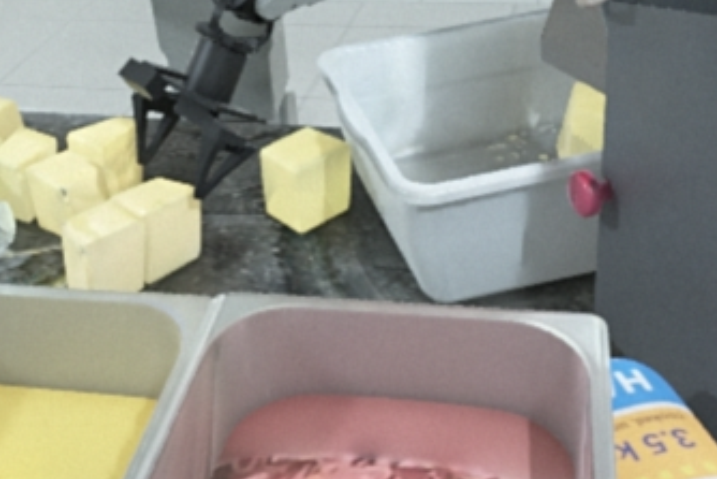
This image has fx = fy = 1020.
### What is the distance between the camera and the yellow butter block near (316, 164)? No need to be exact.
It's 112 centimeters away.

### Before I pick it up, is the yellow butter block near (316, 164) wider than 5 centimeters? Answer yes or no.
Yes

